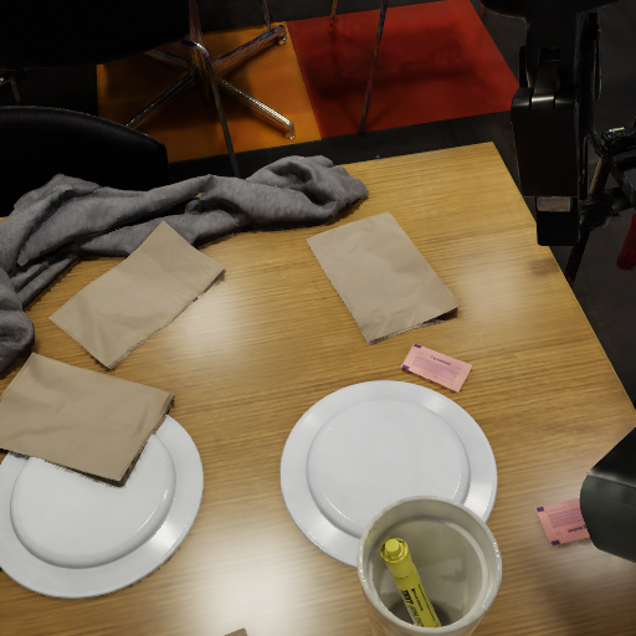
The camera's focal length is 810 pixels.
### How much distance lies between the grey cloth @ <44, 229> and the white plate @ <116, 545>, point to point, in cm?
37.0

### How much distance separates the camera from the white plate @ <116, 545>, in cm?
66.2

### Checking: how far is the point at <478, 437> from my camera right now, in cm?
72.4

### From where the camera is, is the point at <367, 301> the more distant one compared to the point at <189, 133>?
nope

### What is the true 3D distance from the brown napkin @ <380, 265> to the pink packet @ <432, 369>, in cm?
14.7

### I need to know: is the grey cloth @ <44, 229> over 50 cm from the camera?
yep

